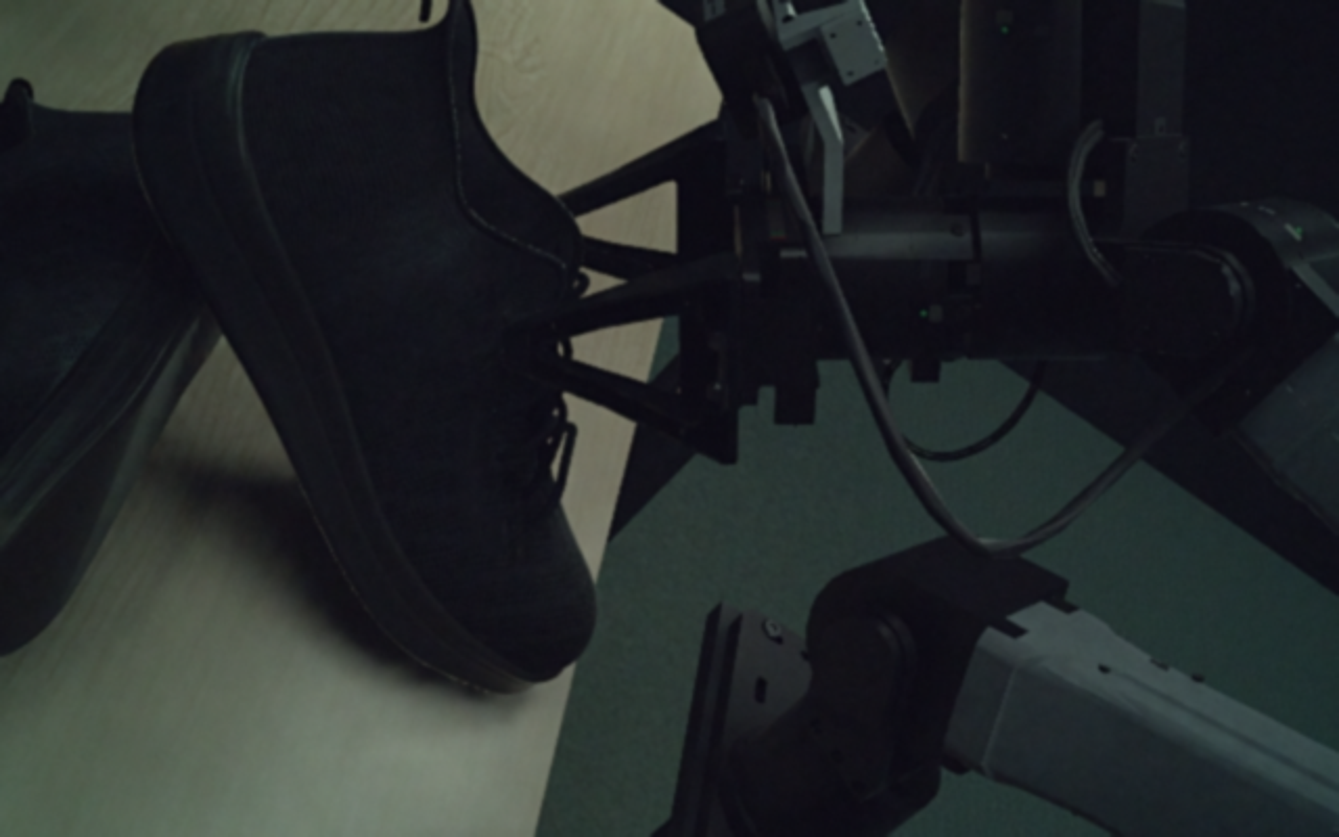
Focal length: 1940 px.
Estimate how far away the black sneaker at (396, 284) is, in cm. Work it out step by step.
True span ≈ 25.8 cm
Edge pixels: (278, 35), (576, 660)
Span in the image = √((576 - 278)² + (660 - 35)²) = 692 px
Depth = focal length · true span / span in the image = 1940 · 25.8 / 692 = 72.3 cm
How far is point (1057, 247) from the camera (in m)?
0.650
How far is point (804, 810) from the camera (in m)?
0.735
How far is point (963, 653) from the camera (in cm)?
67.9
